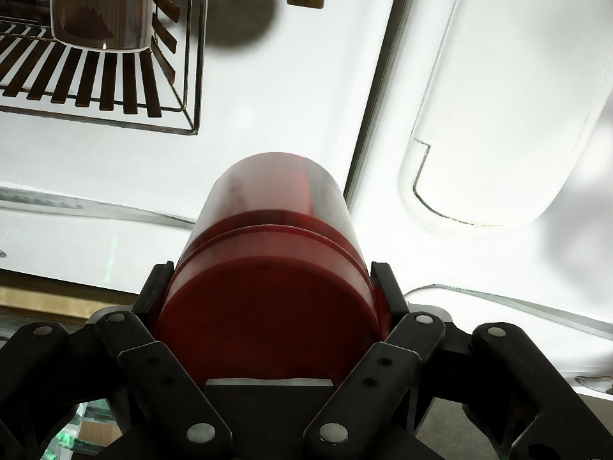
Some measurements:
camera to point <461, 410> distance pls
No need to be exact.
~166 centimetres
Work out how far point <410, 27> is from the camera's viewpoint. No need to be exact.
~39 centimetres
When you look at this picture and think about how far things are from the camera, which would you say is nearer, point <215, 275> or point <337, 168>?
point <215, 275>
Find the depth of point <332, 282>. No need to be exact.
~15 centimetres
